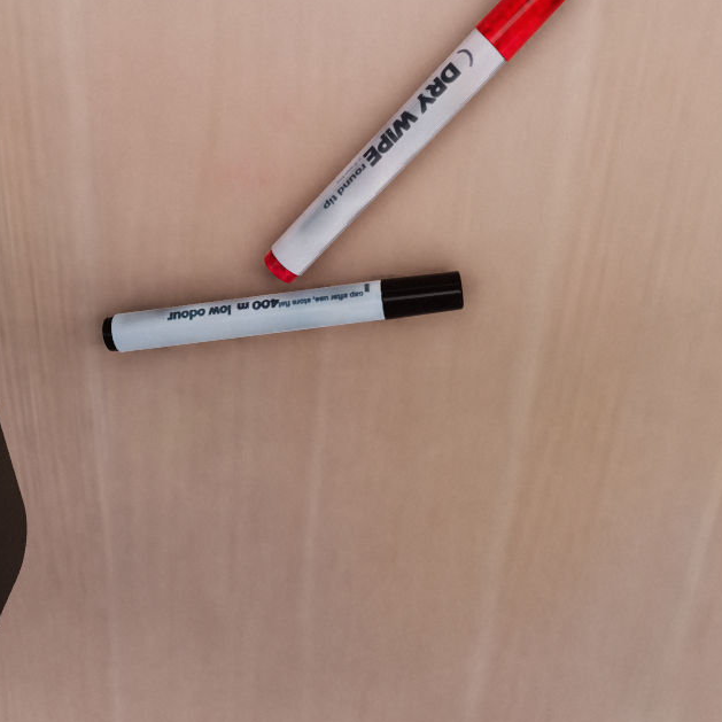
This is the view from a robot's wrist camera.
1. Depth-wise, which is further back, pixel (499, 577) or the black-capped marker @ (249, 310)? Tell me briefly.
That would be pixel (499, 577).
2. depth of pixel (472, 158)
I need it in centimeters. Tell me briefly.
Approximately 32.3 cm.
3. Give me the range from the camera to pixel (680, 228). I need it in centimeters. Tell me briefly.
I'd say 33.2 cm.
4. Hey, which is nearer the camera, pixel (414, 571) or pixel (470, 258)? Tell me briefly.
That's pixel (470, 258).
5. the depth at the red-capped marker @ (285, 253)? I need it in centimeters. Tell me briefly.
Its depth is about 32.4 cm.
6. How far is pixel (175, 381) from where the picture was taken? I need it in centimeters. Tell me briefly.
Looks like 36.6 cm.
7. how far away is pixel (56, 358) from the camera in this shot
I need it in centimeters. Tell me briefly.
It's roughly 36.3 cm from the lens.
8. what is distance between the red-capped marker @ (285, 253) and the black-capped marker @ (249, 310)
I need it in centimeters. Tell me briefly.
Approximately 2.8 cm.
